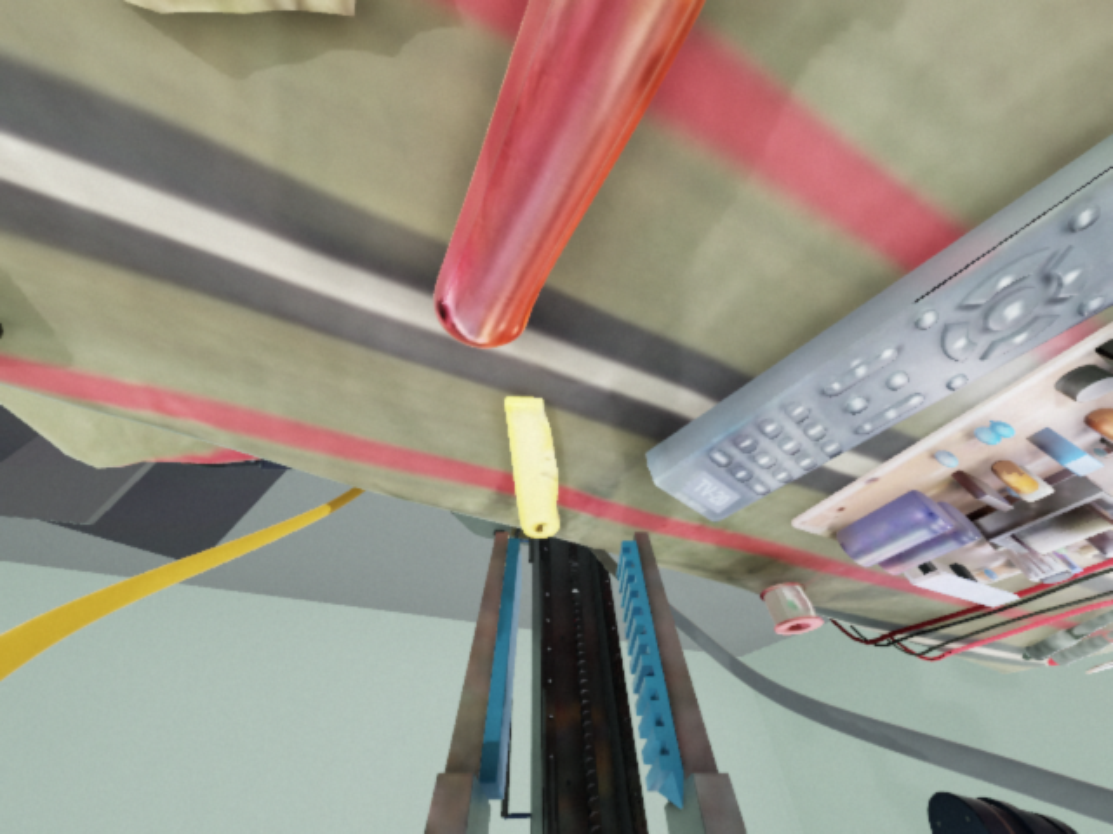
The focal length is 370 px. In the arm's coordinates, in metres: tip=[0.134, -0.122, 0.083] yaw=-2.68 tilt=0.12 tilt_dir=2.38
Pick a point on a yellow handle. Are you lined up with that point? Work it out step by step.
Yellow handle: pixel (524, 435)
Where the gripper would land: (562, 435)
Offset right in the picture ≈ -0.014 m
Offset up in the picture ≈ 0.006 m
Picture right, in the arm's axes = (cos(yaw), sin(yaw)) = (cos(-2.68), sin(-2.68)) = (-0.895, -0.445)
Picture up, in the arm's axes = (-sin(yaw), cos(yaw)) = (0.445, -0.895)
Move = offset right · picture right + offset up · picture up = -0.014 · (-0.895, -0.445) + 0.006 · (0.445, -0.895) = (0.015, 0.001) m
Target = tip + move = (0.134, -0.122) + (0.015, 0.001) = (0.149, -0.121) m
Length of the move = √(0.015² + 0.001²) = 0.015 m
Lined up (within 0.02 m)? 0.015 < 0.02, so yes
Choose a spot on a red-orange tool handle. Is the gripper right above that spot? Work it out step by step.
Red-orange tool handle: pixel (522, 178)
Where the gripper would land: (562, 435)
Offset right in the picture ≈ -0.009 m
Offset up in the picture ≈ 0.088 m
Picture right, in the arm's axes = (cos(yaw), sin(yaw)) = (cos(-2.68), sin(-2.68)) = (-0.895, -0.445)
Picture up, in the arm's axes = (-sin(yaw), cos(yaw)) = (0.445, -0.895)
Move = offset right · picture right + offset up · picture up = -0.009 · (-0.895, -0.445) + 0.088 · (0.445, -0.895) = (0.047, -0.075) m
Target = tip + move = (0.134, -0.122) + (0.047, -0.075) = (0.181, -0.197) m
Length of the move = √(0.047² + (-0.075)²) = 0.089 m
Lined up (within 0.02 m)? 0.089 ≥ 0.02, so no
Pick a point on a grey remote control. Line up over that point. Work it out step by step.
Grey remote control: pixel (952, 315)
Where the gripper would land: (562, 435)
Offset right in the picture ≈ 0.102 m
Offset up in the picture ≈ 0.054 m
Picture right, in the arm's axes = (cos(yaw), sin(yaw)) = (cos(-2.68), sin(-2.68)) = (-0.895, -0.445)
Picture up, in the arm's axes = (-sin(yaw), cos(yaw)) = (0.445, -0.895)
Move = offset right · picture right + offset up · picture up = 0.102 · (-0.895, -0.445) + 0.054 · (0.445, -0.895) = (-0.067, -0.094) m
Target = tip + move = (0.134, -0.122) + (-0.067, -0.094) = (0.067, -0.216) m
Length of the move = √((-0.067)² + (-0.094)²) = 0.115 m
Already lined up (within 0.02 m)? 0.115 ≥ 0.02, so no
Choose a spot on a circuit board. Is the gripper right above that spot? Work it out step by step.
Circuit board: pixel (1009, 471)
Where the gripper would land: (562, 435)
Offset right in the picture ≈ 0.184 m
Offset up in the picture ≈ -0.019 m
Picture right, in the arm's axes = (cos(yaw), sin(yaw)) = (cos(-2.68), sin(-2.68)) = (-0.895, -0.445)
Picture up, in the arm's axes = (-sin(yaw), cos(yaw)) = (0.445, -0.895)
Move = offset right · picture right + offset up · picture up = 0.184 · (-0.895, -0.445) + (-0.019) · (0.445, -0.895) = (-0.173, -0.065) m
Target = tip + move = (0.134, -0.122) + (-0.173, -0.065) = (-0.039, -0.187) m
Length of the move = √((-0.173)² + (-0.065)²) = 0.185 m
Lined up (within 0.02 m)? 0.185 ≥ 0.02, so no
